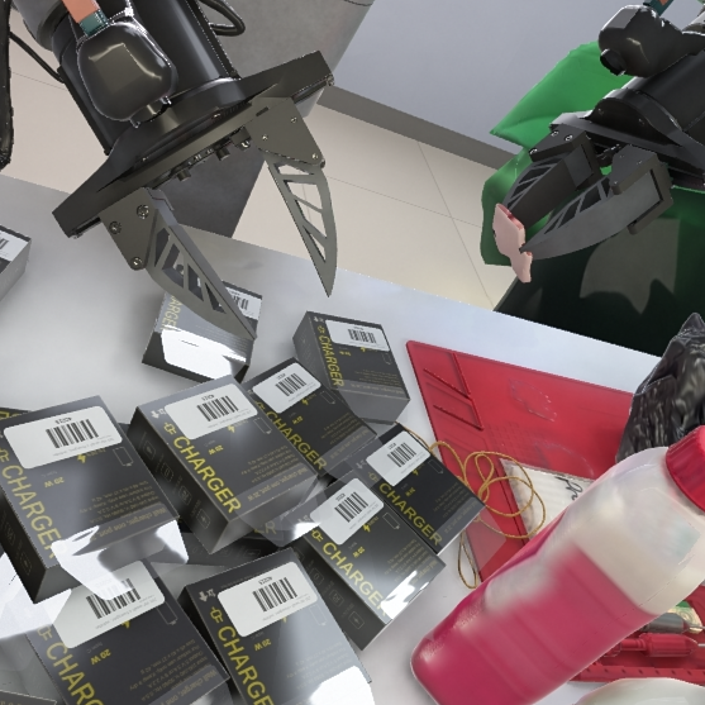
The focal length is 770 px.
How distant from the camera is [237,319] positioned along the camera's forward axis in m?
0.379

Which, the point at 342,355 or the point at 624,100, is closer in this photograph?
the point at 624,100

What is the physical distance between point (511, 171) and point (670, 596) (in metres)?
0.953

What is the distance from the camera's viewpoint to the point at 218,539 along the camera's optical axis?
0.422 m

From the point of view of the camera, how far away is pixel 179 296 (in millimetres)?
372

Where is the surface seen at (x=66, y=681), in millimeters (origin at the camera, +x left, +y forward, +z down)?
(132, 349, 152)

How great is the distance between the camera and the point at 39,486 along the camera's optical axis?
14.83 inches

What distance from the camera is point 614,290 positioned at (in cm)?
117.9

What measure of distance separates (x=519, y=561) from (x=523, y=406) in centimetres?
34.7

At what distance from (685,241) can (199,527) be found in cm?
96.3

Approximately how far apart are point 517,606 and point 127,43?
0.325m

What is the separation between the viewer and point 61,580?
14.39 inches

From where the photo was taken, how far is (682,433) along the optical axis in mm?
675

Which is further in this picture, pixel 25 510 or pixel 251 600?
pixel 251 600

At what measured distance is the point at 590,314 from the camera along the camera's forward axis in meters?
1.197

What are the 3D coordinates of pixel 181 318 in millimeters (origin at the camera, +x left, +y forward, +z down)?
(127, 566, -25)

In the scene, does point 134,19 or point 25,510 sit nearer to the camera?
point 134,19
